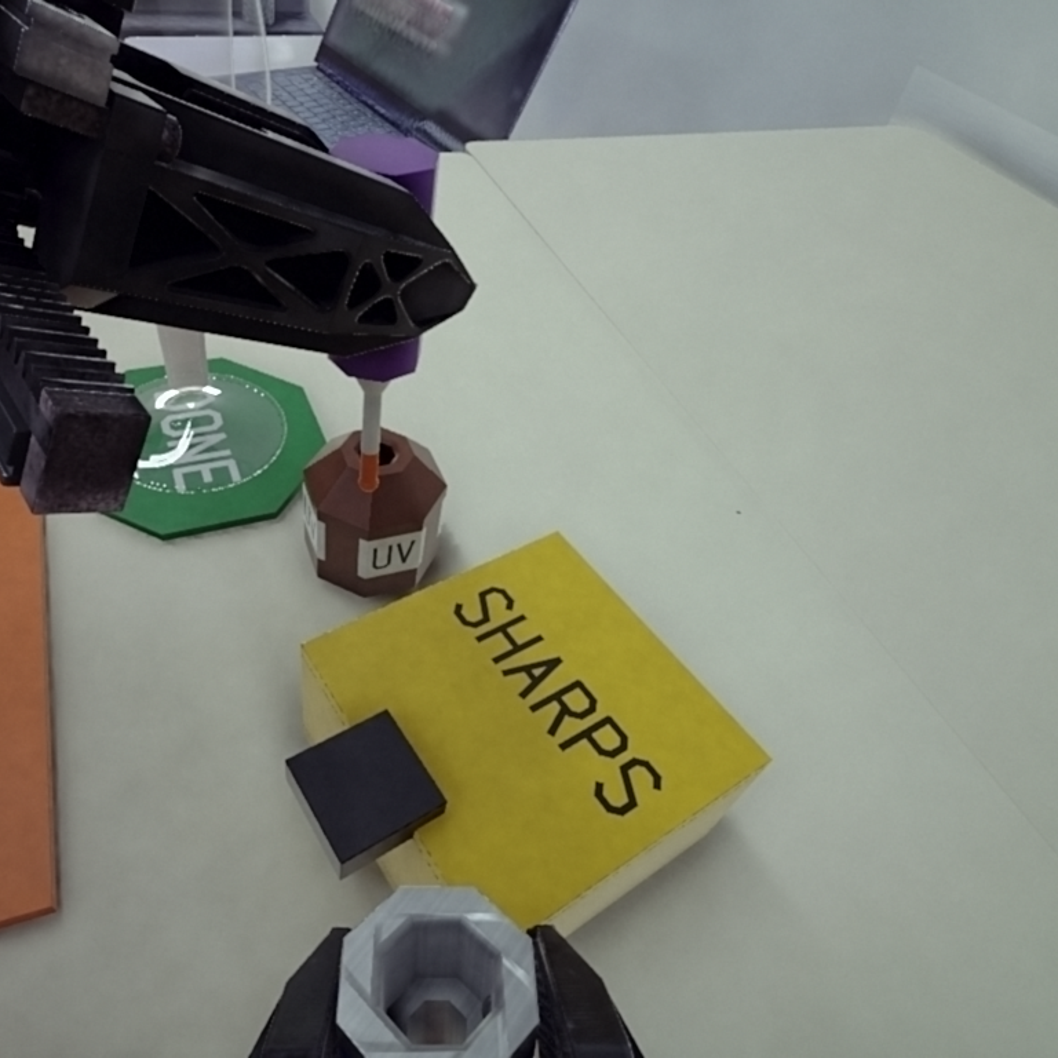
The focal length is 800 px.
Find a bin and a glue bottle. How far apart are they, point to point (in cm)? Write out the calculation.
Bin: at (526, 755), depth: about 18.6 cm
Glue bottle: at (409, 477), depth: about 25.0 cm
Offset across the image: about 7.5 cm
Depth offset = 25.0 - 18.6 = 6.4 cm
Straight-line distance = sqrt(offset across the image^2 + depth offset^2) = sqrt(7.5^2 + 6.4^2) = 9.9 cm
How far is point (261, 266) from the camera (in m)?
0.108
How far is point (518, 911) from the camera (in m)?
0.163
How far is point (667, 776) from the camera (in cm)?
18.7
